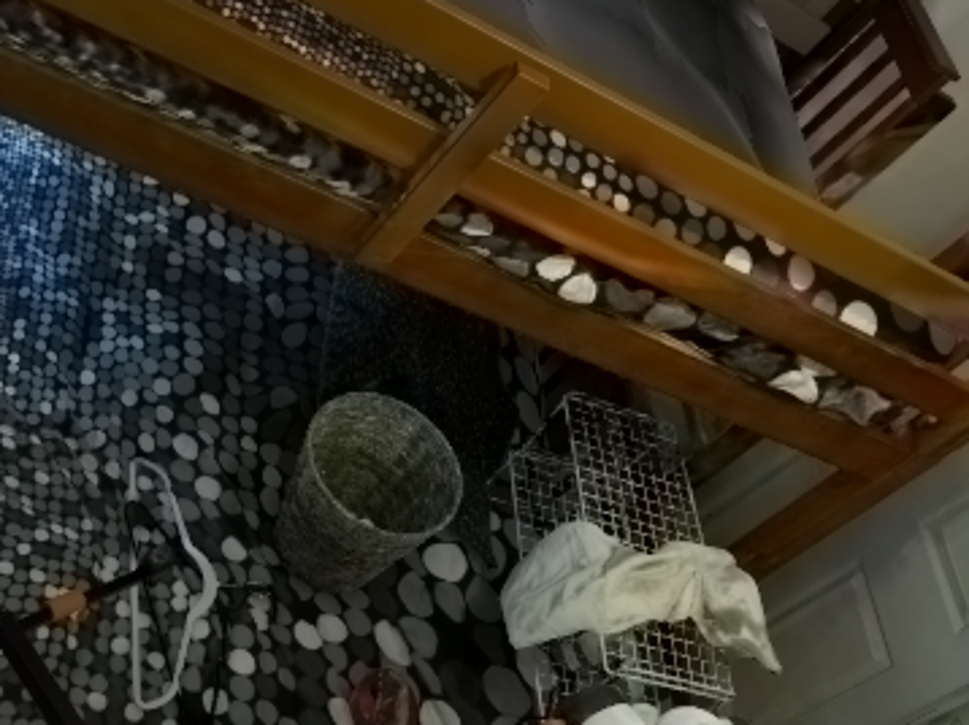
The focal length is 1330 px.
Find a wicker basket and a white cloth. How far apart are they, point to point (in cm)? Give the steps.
Wicker basket: at (339, 528), depth ≈ 210.4 cm
White cloth: at (726, 607), depth ≈ 213.8 cm
Gap across the image ≈ 63.6 cm
Depth gap = 213.8 - 210.4 = 3.4 cm
Total distance = sqrt(gap across the image^2 + depth gap^2) = sqrt(63.6^2 + 3.4^2) = 63.7 cm
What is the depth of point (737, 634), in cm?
212.4
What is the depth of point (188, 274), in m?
2.528
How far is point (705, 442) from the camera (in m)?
2.753
